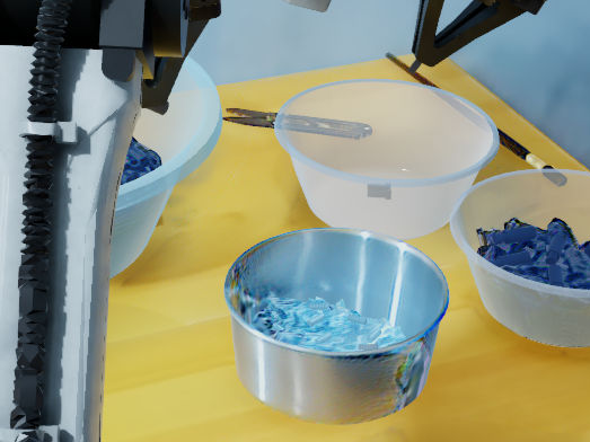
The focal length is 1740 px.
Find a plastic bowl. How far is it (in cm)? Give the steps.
Position in the image: (335, 146)
Endpoints: (276, 136), (477, 174)
Size in the image = sqrt((477 - 276)^2 + (174 - 136)^2) = 205 px
True size ≈ 13.2 cm
Distance = focal length * true size / size in the image = 1740 * 13.2 / 205 = 112.0 cm
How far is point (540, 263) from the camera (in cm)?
106.5
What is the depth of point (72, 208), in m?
0.598
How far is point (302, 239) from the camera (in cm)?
102.4
